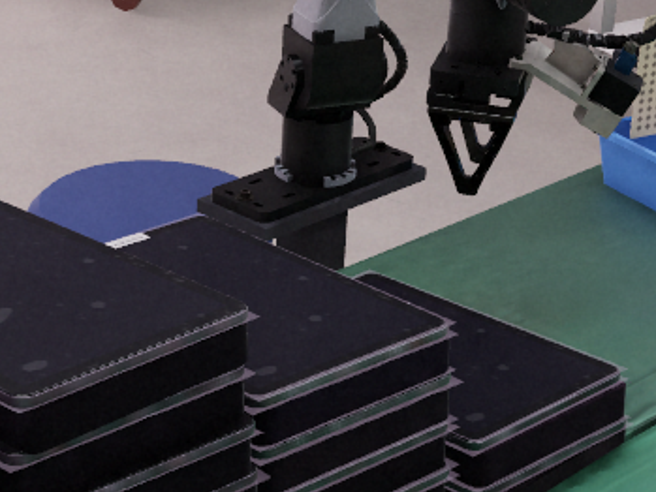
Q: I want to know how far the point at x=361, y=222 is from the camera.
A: 3.52 metres
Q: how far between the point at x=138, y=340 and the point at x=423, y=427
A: 0.25 metres
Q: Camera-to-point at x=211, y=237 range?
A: 1.30 metres
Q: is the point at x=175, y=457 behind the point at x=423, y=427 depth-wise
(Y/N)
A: N
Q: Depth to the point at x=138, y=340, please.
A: 0.99 metres
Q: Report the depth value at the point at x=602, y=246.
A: 1.70 metres
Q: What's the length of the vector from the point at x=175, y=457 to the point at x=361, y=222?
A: 2.51 metres
